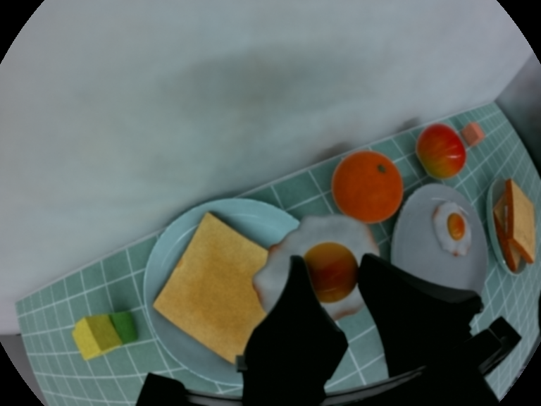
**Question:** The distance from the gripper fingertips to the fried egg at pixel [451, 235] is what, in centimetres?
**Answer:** 20.9 centimetres

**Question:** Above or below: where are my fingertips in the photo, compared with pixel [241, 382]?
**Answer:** above

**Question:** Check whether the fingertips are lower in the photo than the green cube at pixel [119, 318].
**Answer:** no

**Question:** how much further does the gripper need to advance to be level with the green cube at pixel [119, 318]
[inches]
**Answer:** 0.7 inches

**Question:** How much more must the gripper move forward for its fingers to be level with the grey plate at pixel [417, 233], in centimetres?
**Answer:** 8.5 centimetres

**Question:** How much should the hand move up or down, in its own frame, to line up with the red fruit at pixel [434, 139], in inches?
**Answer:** up by 3.4 inches

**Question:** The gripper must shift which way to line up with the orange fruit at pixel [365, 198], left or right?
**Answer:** right

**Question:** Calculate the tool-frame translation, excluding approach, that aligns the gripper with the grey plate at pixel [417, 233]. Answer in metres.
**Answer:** right by 0.142 metres, down by 0.026 metres

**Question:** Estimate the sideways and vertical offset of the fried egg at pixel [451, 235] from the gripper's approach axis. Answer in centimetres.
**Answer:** right by 19.5 centimetres, down by 2.7 centimetres

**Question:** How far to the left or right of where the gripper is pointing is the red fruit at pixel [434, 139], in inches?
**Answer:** right by 6.4 inches

